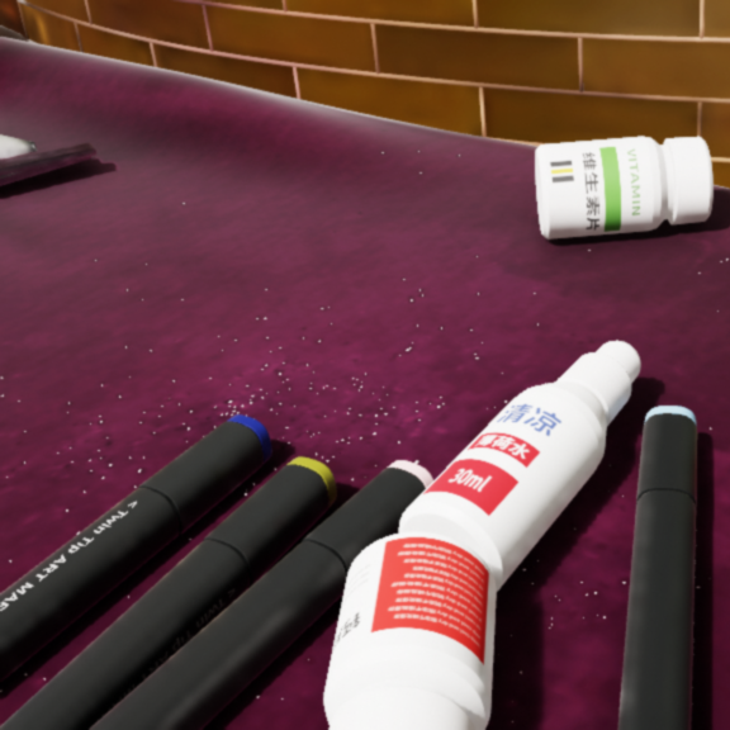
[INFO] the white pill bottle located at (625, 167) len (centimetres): 5.1
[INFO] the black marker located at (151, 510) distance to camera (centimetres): 31.1
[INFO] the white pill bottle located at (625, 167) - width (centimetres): 3.4
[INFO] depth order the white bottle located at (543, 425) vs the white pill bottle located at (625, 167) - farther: white pill bottle
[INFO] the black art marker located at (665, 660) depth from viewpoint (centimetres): 25.6
